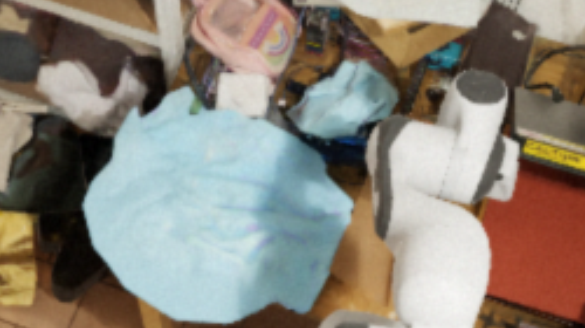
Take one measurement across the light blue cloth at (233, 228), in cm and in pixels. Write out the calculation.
Actual size ~ 34.4 cm
Edges: (159, 198), (325, 266)
Apparent size = sqrt((325 - 159)**2 + (266 - 198)**2) = 179 px
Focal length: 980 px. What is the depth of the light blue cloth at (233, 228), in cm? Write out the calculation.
Depth = focal length * actual size / apparent size = 980 * 34.4 / 179 = 188.3 cm
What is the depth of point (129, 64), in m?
2.359
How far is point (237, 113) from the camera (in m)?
1.929
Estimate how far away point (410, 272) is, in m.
1.096
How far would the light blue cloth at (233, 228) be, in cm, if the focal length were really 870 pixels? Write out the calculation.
Depth = focal length * actual size / apparent size = 870 * 34.4 / 179 = 167.2 cm
